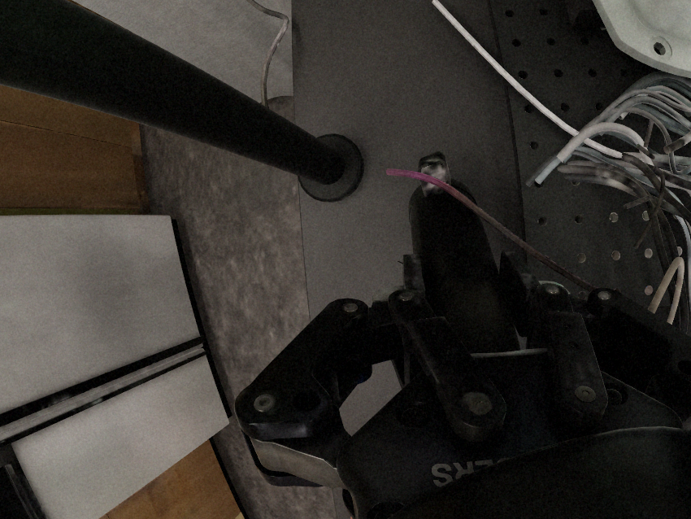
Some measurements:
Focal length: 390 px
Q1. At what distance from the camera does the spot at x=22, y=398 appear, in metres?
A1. 0.693

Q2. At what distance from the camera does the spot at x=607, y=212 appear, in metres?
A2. 0.214

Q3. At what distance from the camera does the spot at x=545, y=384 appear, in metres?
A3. 0.085

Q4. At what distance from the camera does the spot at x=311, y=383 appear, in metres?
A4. 0.091

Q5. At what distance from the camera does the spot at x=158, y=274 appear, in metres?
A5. 1.289

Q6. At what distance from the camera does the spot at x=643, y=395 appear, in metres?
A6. 0.073

